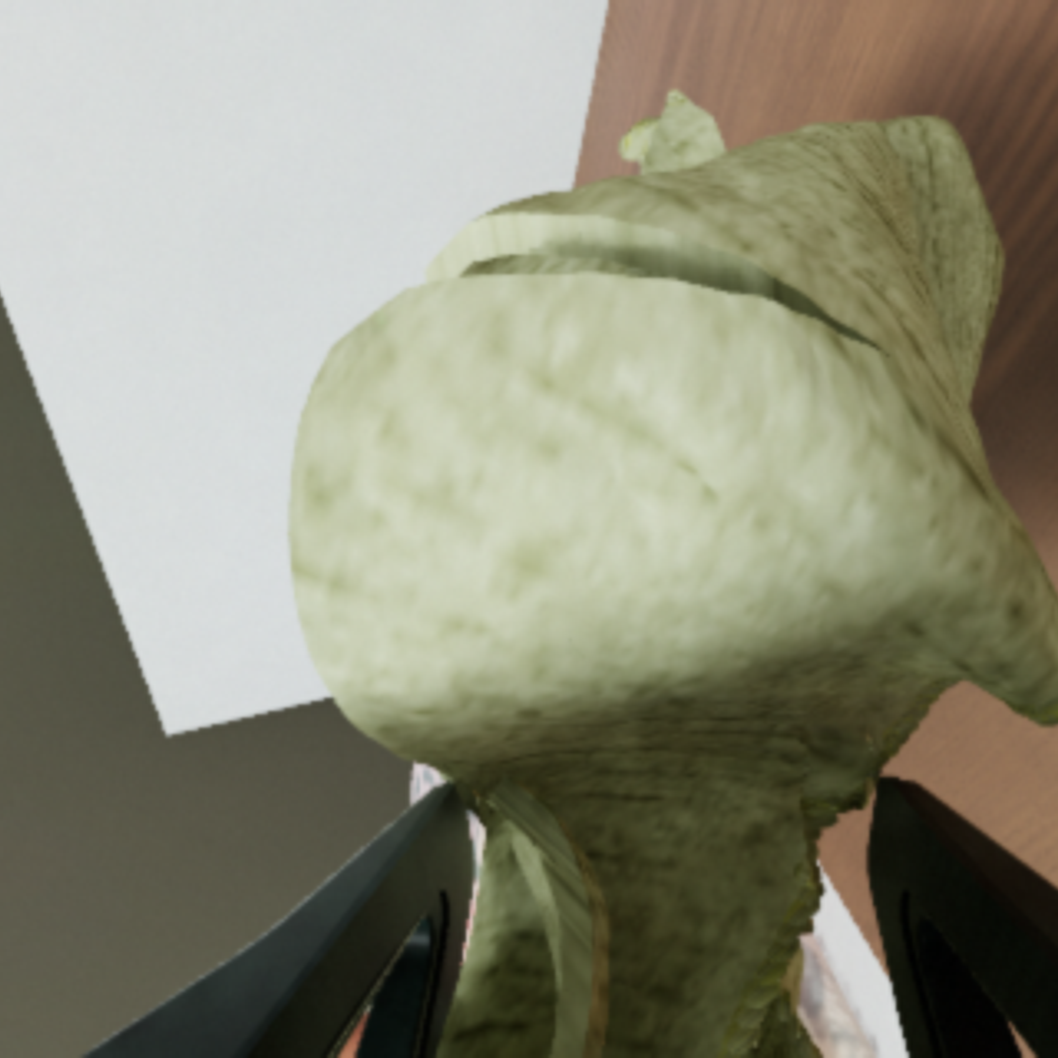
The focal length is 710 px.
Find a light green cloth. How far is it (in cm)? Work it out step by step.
Pixel: (636, 586)
Edges: (314, 663), (1018, 517)
Size in the image = sqrt((1018 - 314)^2 + (663 - 517)^2) = 719 px
Real size: about 5.0 cm
Depth = focal length * real size / size in the image = 710 * 5.0 / 719 = 4.9 cm
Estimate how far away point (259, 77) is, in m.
0.384
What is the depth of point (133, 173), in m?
0.390
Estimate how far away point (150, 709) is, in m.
0.701
